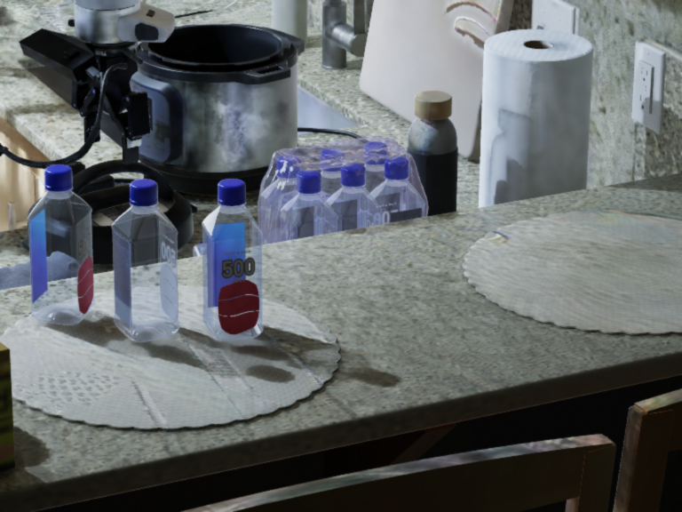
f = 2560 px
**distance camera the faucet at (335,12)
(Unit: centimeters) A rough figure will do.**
417

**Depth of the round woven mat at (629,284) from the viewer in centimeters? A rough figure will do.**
305

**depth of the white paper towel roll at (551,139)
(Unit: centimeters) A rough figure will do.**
337

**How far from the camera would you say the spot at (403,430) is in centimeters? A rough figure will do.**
274

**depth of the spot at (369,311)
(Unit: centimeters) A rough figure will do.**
298

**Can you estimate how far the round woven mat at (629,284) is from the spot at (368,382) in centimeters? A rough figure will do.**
41

